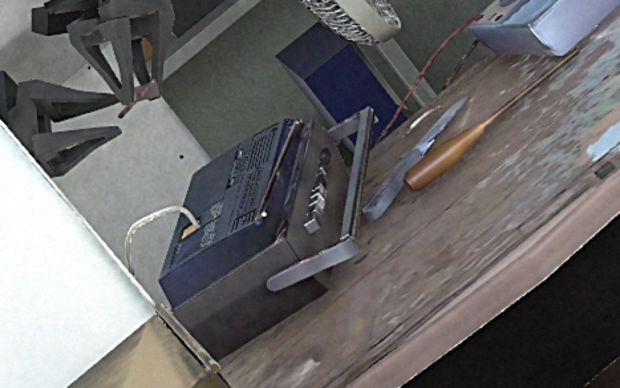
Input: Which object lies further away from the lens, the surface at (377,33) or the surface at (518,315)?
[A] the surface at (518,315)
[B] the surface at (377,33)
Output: [B] the surface at (377,33)
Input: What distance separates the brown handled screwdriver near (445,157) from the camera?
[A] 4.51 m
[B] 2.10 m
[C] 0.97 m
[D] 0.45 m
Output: [B] 2.10 m
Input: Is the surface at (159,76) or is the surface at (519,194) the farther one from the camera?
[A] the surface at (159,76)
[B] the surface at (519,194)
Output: [A] the surface at (159,76)
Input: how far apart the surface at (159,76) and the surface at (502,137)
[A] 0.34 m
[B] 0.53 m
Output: [A] 0.34 m
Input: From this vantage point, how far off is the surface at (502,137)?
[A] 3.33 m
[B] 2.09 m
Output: [B] 2.09 m
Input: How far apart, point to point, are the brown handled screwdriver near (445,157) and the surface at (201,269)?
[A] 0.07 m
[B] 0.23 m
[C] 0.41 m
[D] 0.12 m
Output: [B] 0.23 m
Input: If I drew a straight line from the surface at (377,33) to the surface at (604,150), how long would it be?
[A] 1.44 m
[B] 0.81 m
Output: [B] 0.81 m
